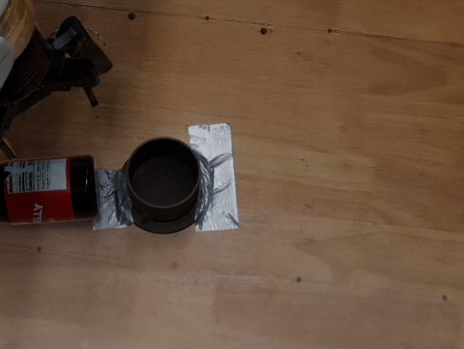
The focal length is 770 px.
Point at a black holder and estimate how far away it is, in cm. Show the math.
Location: (164, 181)
Endpoints: (154, 137), (175, 232)
Span in pixels = sqrt((175 - 154)^2 + (232 - 137)^2) = 97 px
Real span: about 11.2 cm
Depth = focal length * real span / span in pixels = 770 * 11.2 / 97 = 88.9 cm
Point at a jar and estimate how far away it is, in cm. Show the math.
Location: (23, 198)
Endpoints: (37, 157), (42, 223)
Span in pixels = sqrt((42 - 37)^2 + (223 - 157)^2) = 66 px
Real span: about 7.1 cm
Depth = focal length * real span / span in pixels = 770 * 7.1 / 66 = 82.8 cm
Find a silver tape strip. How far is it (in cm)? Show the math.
Location: (216, 188)
Endpoints: (209, 124), (217, 230)
Span in pixels = sqrt((217 - 209)^2 + (230 - 124)^2) = 106 px
Real span: about 12.5 cm
Depth = focal length * real span / span in pixels = 770 * 12.5 / 106 = 90.8 cm
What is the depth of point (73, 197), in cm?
81.5
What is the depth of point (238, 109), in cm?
90.2
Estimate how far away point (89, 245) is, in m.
0.87
